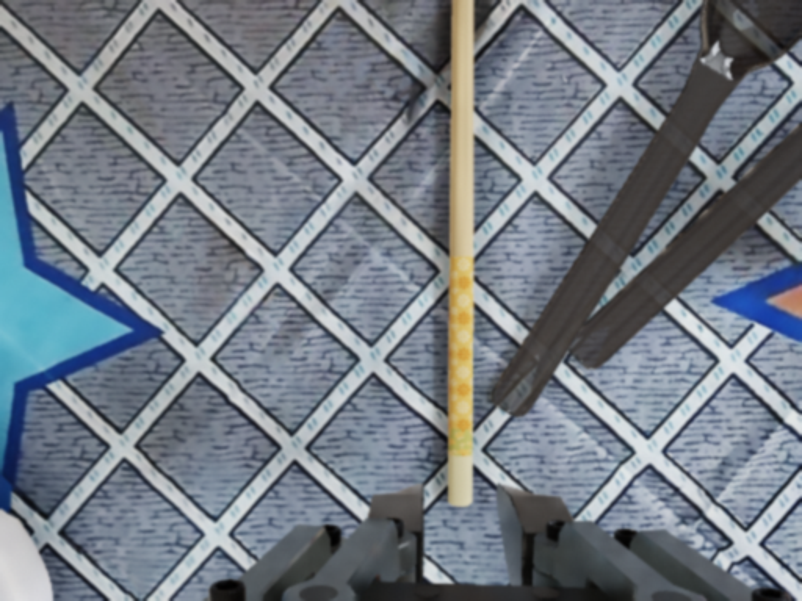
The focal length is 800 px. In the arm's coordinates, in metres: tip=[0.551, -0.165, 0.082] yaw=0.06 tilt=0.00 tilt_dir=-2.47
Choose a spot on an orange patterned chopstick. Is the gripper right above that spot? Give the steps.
Orange patterned chopstick: pixel (466, 420)
Going straight down, the gripper lands at: (456, 464)
Offset right in the image ≈ 0.003 m
Offset up in the image ≈ 0.015 m
Image right, in the arm's axes = (cos(yaw), sin(yaw)) = (cos(0.06), sin(0.06)) = (0.998, 0.060)
Image up, in the arm's axes = (-sin(yaw), cos(yaw)) = (-0.060, 0.998)
Move = offset right × image right + offset up × image up = 0.003 × (0.998, 0.060) + 0.015 × (-0.060, 0.998) = (0.002, 0.015) m
New position = tip + move = (0.551, -0.165) + (0.002, 0.015) = (0.553, -0.150) m
Length of the move = √(0.002² + 0.015²) = 0.015 m
Lined up (within 0.02 m)? 0.015 < 0.02, so yes
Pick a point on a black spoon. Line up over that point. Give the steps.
Black spoon: pixel (754, 188)
Going straight down, the gripper lands at: (456, 464)
Offset right in the image ≈ 0.093 m
Offset up in the image ≈ 0.090 m
Image right, in the arm's axes = (cos(yaw), sin(yaw)) = (cos(0.06), sin(0.06)) = (0.998, 0.060)
Image up, in the arm's axes = (-sin(yaw), cos(yaw)) = (-0.060, 0.998)
Move = offset right × image right + offset up × image up = 0.093 × (0.998, 0.060) + 0.090 × (-0.060, 0.998) = (0.087, 0.095) m
New position = tip + move = (0.551, -0.165) + (0.087, 0.095) = (0.638, -0.070) m
Length of the move = √(0.087² + 0.095²) = 0.129 m
Lined up before the move (within 0.02 m)? 0.129 ≥ 0.02, so no
